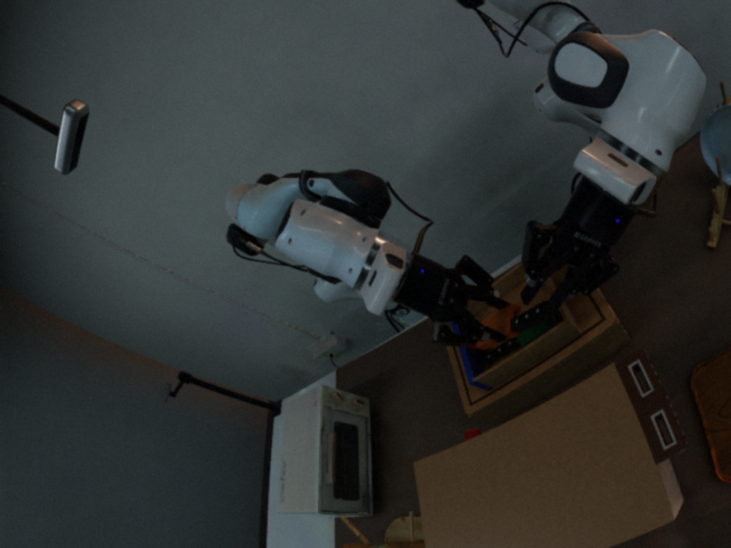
I'd like the distance from the camera to pixel 684,303. [cm] A rough figure will do. Format: JSON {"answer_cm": 51}
For the log: distance between the wooden plate rack at 723,188 and the wooden drawer at 522,395 in cm? A rough figure will do. Format: JSON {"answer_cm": 59}
Judge whether the cabinet at 547,469 lies more than 100 centimetres away from the camera. Format: JSON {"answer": false}
i need the depth for the white oven at 325,478
[cm] A rough figure will do. Format: JSON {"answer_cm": 83}
Give the 3D distance separating the cabinet at 547,469 and the knife at 487,361. [cm] A rough figure will do. Format: JSON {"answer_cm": 28}
